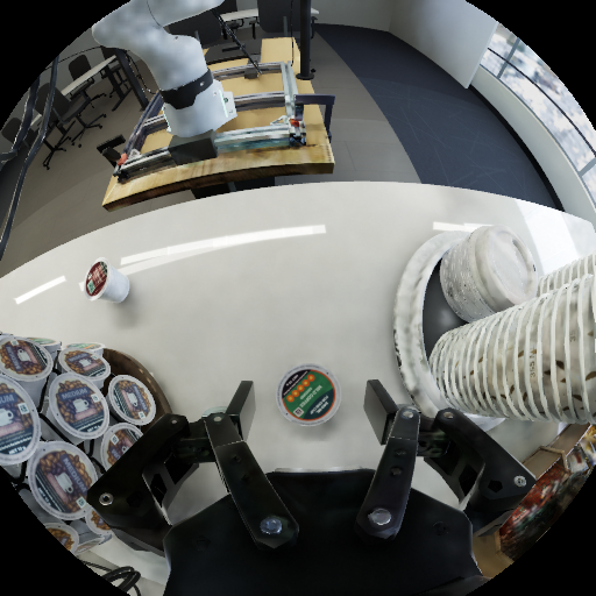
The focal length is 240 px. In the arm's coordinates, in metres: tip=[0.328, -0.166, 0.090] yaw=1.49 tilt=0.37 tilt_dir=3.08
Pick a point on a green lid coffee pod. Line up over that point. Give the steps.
Green lid coffee pod: pixel (317, 388)
Spot straight below the gripper: (307, 384)
Error right in the picture ≈ 0.006 m
Error up in the picture ≈ -0.003 m
Picture right, in the arm's axes = (cos(yaw), sin(yaw)) = (cos(1.49), sin(1.49)) = (0.081, 0.997)
Picture up, in the arm's axes = (-sin(yaw), cos(yaw)) = (-0.997, 0.081)
Move = error right × picture right + error up × picture up = 0.006 × (0.081, 0.997) + (-0.003) × (-0.997, 0.081) = (0.003, 0.006) m
Goal = tip + move = (0.328, -0.166) + (0.003, 0.006) = (0.331, -0.160) m
Distance to move = √(0.003² + 0.006²) = 0.007 m
Lined up before the move (within 0.02 m)? 0.007 < 0.02, so yes
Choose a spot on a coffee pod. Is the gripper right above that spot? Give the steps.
Coffee pod: pixel (98, 281)
Spot straight below the gripper: (307, 384)
Error right in the picture ≈ -0.226 m
Error up in the picture ≈ 0.087 m
Picture right, in the arm's axes = (cos(yaw), sin(yaw)) = (cos(1.49), sin(1.49)) = (0.081, 0.997)
Picture up, in the arm's axes = (-sin(yaw), cos(yaw)) = (-0.997, 0.081)
Move = error right × picture right + error up × picture up = -0.226 × (0.081, 0.997) + 0.087 × (-0.997, 0.081) = (-0.105, -0.218) m
Goal = tip + move = (0.328, -0.166) + (-0.105, -0.218) = (0.223, -0.384) m
Distance to move = √((-0.105)² + (-0.218)²) = 0.242 m
Lined up (within 0.02 m)? 0.242 ≥ 0.02, so no
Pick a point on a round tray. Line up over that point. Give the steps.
Round tray: pixel (412, 313)
Spot straight below the gripper: (307, 384)
Error right in the picture ≈ 0.100 m
Error up in the picture ≈ 0.057 m
Picture right, in the arm's axes = (cos(yaw), sin(yaw)) = (cos(1.49), sin(1.49)) = (0.081, 0.997)
Picture up, in the arm's axes = (-sin(yaw), cos(yaw)) = (-0.997, 0.081)
Move = error right × picture right + error up × picture up = 0.100 × (0.081, 0.997) + 0.057 × (-0.997, 0.081) = (-0.049, 0.104) m
Goal = tip + move = (0.328, -0.166) + (-0.049, 0.104) = (0.279, -0.062) m
Distance to move = √((-0.049)² + 0.104²) = 0.115 m
Lined up before the move (within 0.02 m)? 0.115 ≥ 0.02, so no
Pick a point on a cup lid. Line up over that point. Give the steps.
Cup lid: pixel (505, 271)
Spot straight below the gripper: (307, 384)
Error right in the picture ≈ 0.172 m
Error up in the picture ≈ 0.079 m
Picture right, in the arm's axes = (cos(yaw), sin(yaw)) = (cos(1.49), sin(1.49)) = (0.081, 0.997)
Picture up, in the arm's axes = (-sin(yaw), cos(yaw)) = (-0.997, 0.081)
Move = error right × picture right + error up × picture up = 0.172 × (0.081, 0.997) + 0.079 × (-0.997, 0.081) = (-0.065, 0.178) m
Goal = tip + move = (0.328, -0.166) + (-0.065, 0.178) = (0.263, 0.012) m
Distance to move = √((-0.065)² + 0.178²) = 0.189 m
Lined up before the move (within 0.02 m)? 0.189 ≥ 0.02, so no
